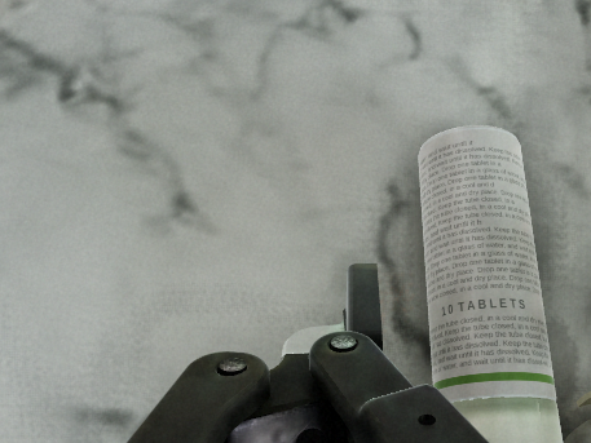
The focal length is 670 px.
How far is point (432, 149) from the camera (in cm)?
18.2
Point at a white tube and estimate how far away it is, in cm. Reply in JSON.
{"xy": [486, 196], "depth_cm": 17.0}
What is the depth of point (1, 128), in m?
0.209
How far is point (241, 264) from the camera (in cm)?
19.2
